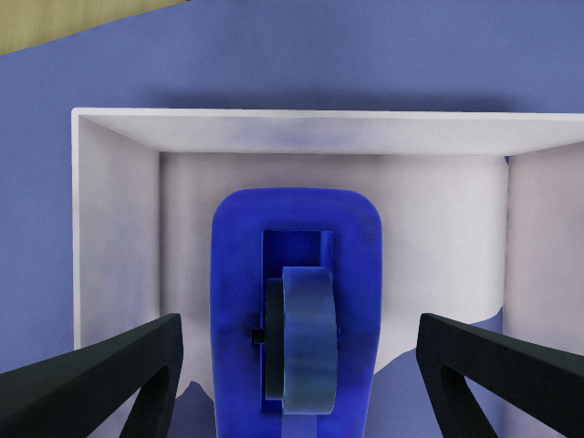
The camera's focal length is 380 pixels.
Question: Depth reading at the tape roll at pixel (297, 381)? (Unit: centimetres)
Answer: 9 centimetres or so.

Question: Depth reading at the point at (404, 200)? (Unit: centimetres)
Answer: 16 centimetres or so.

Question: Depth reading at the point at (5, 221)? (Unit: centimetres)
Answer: 15 centimetres or so.

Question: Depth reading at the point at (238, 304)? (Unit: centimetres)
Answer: 11 centimetres or so.

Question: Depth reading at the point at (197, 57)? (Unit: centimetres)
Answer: 15 centimetres or so.

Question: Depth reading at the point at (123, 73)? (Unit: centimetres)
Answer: 15 centimetres or so.

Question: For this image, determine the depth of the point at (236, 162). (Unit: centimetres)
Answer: 16 centimetres or so.

